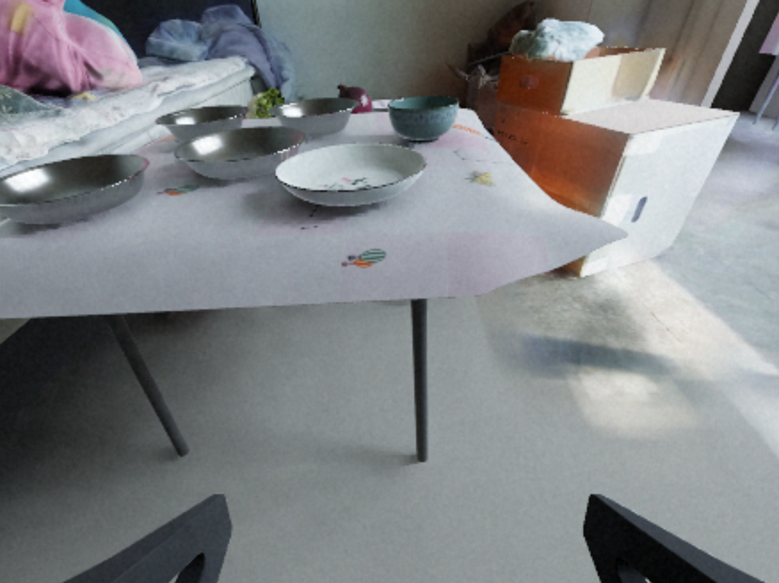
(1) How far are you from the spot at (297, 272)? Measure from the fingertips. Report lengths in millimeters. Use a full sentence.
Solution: Measured at the fingertips, my distance to the spot at (297, 272) is 280 mm.
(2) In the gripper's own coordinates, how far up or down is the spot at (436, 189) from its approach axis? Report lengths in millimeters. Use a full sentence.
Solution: The up/down offset of the spot at (436, 189) from the tool axis, in gripper coordinates, is 91 mm up.
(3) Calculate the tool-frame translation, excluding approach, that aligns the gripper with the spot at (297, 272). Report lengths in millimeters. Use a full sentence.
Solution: Aligning the claw with the spot at (297, 272) in the gripper's own frame takes 91 mm to the left and 17 mm up.
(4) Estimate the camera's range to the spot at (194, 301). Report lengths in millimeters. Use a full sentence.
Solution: Seen from the camera, the spot at (194, 301) lies at a depth of 346 mm.
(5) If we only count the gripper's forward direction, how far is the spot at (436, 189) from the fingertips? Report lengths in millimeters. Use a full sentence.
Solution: Along where the gripper points, the separation between its tips and the spot at (436, 189) is 408 mm.
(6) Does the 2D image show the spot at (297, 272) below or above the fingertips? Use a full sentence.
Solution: In the 2D image, the spot at (297, 272) is above the fingertips.
